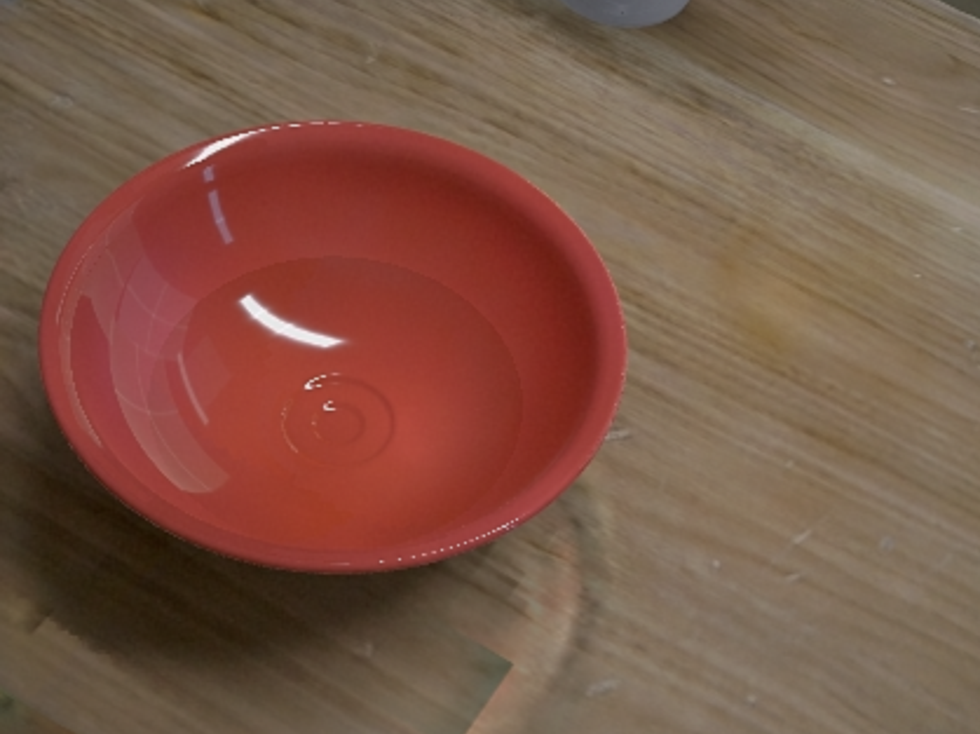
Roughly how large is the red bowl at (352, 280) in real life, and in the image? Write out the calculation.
Actual span ≈ 16.3 cm
Edges: (37, 347), (627, 347)
Span in pixels = 627 − 37 = 590 px
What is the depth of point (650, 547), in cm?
48.2
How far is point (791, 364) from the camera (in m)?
0.536
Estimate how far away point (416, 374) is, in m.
0.499
